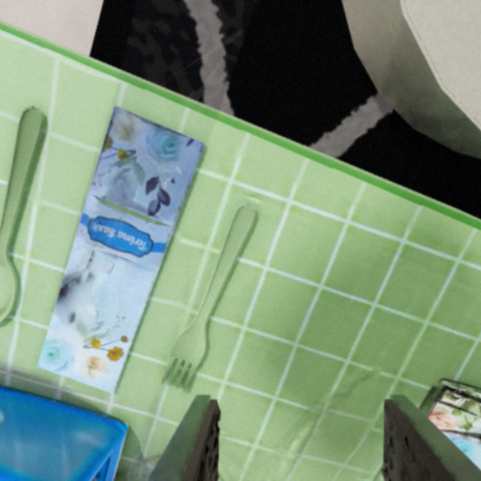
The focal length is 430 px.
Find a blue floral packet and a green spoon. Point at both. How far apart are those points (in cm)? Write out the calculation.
Blue floral packet: pixel (160, 154), depth ≈ 26.9 cm
Green spoon: pixel (32, 114), depth ≈ 27.0 cm
Offset across the image ≈ 8.4 cm
Depth offset = 27.0 - 26.9 = 0.1 cm
Distance = sqrt(offset across the image^2 + depth offset^2) = sqrt(8.4^2 + 0.1^2) = 8.4 cm
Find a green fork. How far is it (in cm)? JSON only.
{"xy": [231, 248], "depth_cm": 29.4}
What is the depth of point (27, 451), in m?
0.297
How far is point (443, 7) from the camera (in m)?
0.328
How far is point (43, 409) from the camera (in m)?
0.328
